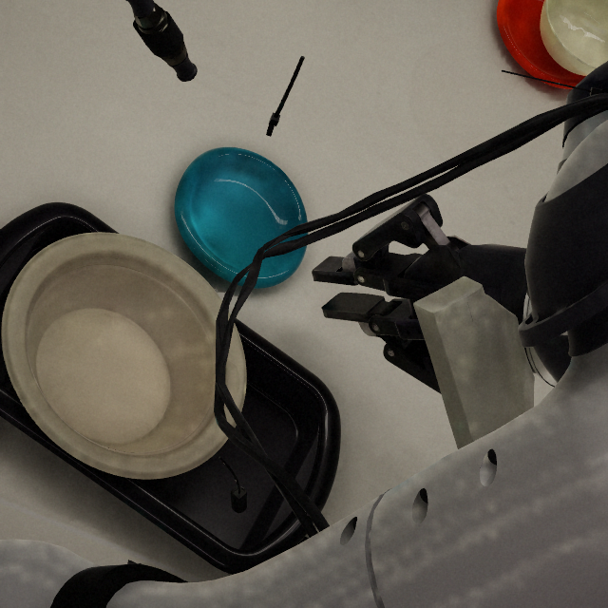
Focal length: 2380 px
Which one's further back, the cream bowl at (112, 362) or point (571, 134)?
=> the cream bowl at (112, 362)
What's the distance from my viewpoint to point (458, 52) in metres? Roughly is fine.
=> 1.7m
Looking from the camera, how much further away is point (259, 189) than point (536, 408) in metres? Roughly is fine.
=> 0.7m
